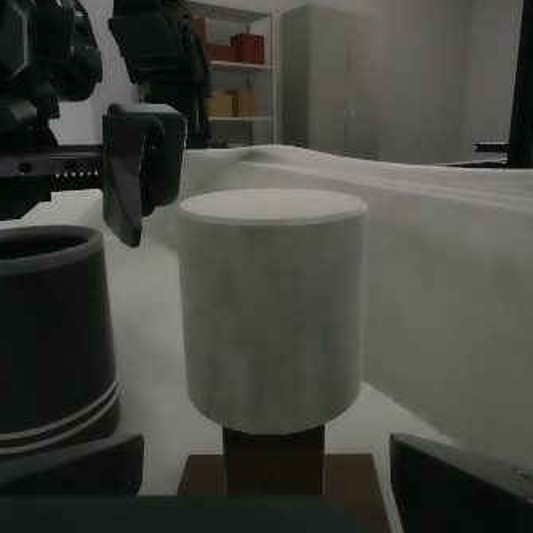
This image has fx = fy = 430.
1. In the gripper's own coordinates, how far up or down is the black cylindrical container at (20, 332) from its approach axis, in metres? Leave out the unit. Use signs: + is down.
-0.026
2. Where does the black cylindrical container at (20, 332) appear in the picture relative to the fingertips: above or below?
above
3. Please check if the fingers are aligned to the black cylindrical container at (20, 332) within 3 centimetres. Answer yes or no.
no
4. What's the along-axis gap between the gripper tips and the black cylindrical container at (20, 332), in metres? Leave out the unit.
0.029
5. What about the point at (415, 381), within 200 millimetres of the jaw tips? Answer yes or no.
yes
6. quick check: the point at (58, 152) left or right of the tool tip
left
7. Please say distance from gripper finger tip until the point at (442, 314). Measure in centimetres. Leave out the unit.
10.5
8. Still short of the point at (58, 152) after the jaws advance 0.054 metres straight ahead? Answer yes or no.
yes
